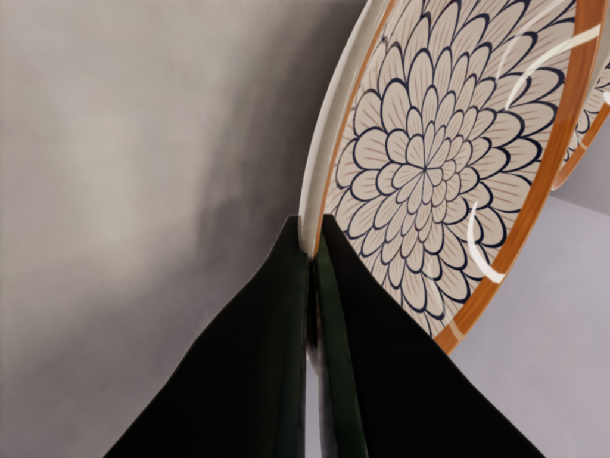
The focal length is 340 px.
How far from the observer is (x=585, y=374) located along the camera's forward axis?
29.3cm

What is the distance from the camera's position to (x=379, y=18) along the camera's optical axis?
63mm

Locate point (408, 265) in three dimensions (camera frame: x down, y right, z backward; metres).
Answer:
(0.020, 0.058, -0.188)

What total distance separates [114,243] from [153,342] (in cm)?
4.0

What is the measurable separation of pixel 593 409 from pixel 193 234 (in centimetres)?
33.6

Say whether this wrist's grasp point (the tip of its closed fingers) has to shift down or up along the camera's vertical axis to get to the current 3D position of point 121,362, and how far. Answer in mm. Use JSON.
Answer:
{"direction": "down", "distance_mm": 32}

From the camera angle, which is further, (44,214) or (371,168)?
(371,168)

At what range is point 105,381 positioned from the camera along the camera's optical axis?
101 mm

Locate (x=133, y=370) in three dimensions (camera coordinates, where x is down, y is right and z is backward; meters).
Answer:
(0.045, -0.054, -0.107)

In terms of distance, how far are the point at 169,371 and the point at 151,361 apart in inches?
0.44

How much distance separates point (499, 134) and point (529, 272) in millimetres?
292

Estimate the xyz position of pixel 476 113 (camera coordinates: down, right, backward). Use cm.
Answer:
(-6.0, 8.9, -17.8)

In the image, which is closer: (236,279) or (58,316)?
(58,316)

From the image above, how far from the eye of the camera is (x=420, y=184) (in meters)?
0.16

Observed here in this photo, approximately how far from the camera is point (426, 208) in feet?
0.58

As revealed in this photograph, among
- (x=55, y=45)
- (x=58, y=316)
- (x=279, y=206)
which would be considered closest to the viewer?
(x=55, y=45)

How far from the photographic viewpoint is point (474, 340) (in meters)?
0.32

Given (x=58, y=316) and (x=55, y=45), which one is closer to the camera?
(x=55, y=45)

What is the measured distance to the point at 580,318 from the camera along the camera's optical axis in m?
0.35

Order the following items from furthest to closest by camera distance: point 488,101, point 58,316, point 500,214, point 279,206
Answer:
point 500,214
point 488,101
point 279,206
point 58,316

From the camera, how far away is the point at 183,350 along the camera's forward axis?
119mm

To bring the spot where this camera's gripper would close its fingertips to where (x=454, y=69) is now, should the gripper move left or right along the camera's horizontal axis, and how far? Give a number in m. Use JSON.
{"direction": "right", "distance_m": 0.064}

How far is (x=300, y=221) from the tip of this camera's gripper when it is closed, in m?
0.03

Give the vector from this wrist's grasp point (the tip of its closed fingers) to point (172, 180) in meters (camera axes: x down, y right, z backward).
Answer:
(-0.021, -0.035, 0.013)

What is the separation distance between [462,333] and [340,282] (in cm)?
16.4

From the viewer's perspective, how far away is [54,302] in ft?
0.26

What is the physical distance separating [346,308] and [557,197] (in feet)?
2.32
